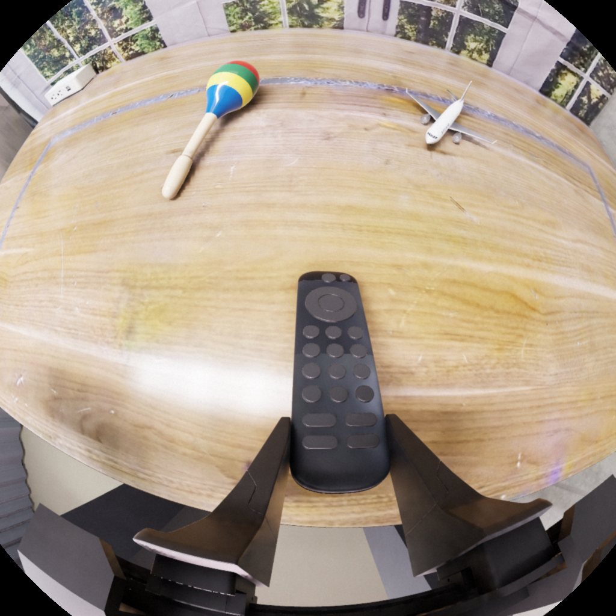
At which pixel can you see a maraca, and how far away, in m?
(235,82), 0.201 m

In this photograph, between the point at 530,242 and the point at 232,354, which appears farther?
the point at 530,242

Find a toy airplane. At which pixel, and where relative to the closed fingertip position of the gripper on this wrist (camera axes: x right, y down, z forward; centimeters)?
[455, 110], offset (16.2, -28.6, 11.0)

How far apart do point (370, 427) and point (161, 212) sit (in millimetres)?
242

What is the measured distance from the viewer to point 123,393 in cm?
17.7

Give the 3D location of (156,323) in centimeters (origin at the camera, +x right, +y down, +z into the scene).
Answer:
(-12.1, 1.2, 19.0)

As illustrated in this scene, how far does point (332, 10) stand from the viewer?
10.93 inches

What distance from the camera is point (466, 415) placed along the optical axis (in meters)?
0.172

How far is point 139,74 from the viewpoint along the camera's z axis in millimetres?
298

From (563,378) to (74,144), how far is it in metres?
0.722

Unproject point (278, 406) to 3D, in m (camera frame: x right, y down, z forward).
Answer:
(-0.020, 0.069, 0.176)

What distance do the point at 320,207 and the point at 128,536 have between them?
472mm

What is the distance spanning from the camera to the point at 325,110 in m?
0.244

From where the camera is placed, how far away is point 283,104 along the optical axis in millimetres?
247

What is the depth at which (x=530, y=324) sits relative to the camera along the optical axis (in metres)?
0.188

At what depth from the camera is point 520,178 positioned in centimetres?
22.8

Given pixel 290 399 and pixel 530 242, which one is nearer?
pixel 290 399

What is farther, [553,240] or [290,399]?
[553,240]

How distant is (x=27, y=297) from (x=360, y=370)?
1.239 feet
